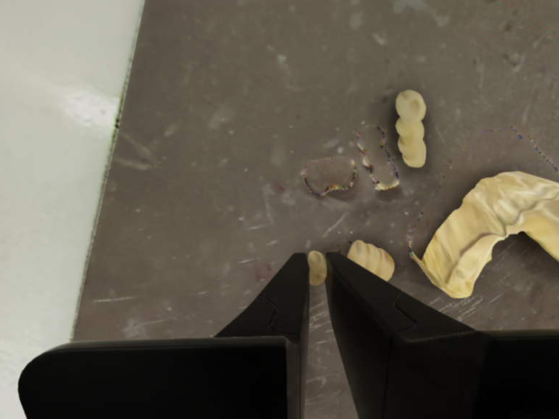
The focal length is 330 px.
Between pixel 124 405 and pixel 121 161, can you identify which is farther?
pixel 121 161

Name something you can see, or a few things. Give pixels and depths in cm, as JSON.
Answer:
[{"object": "yellow dental model", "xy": [482, 216], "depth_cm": 12.2}]

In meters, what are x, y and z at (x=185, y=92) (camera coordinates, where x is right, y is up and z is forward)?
(-0.034, 0.043, 0.122)

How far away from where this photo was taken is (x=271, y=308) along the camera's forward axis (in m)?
0.07

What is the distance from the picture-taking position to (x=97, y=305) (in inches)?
5.90

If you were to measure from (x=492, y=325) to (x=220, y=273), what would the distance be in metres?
0.13

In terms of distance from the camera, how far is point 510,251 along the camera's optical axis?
0.15 m

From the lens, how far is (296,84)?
0.400 feet

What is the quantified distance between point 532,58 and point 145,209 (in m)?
0.16

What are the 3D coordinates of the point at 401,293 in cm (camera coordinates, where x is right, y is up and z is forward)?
(2.7, -1.9, 7.3)

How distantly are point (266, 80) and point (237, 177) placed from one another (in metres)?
0.04

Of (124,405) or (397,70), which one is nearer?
(124,405)

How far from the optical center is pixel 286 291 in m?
0.08

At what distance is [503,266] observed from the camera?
0.15 metres

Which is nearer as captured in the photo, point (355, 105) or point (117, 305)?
point (355, 105)

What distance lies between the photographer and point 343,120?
12.7 centimetres

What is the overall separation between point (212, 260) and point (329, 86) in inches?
3.34

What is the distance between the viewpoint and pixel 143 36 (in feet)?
0.38
